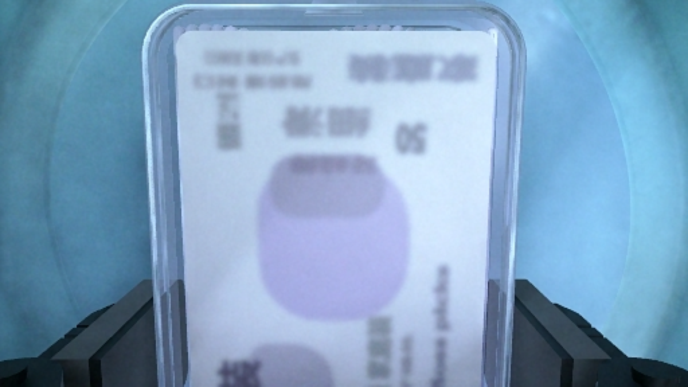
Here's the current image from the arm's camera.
Q1. So how far away from us is the point at (2, 172) in this picture, in cm? Number only.
A1. 14.1

Q2. From the camera's point of view, which is nearer: the point at (234, 88) or the point at (552, 231)?
A2. point at (234, 88)

Q3. distance from camera to the point at (518, 333), in cm? Number only.
A3. 8.8

Q4. What's the camera's distance to the point at (7, 297), in cm? Number only.
A4. 14.4

Q5. Give the depth of the point at (578, 109) relative to the camera. Answer in cm. Number only.
A5. 13.8

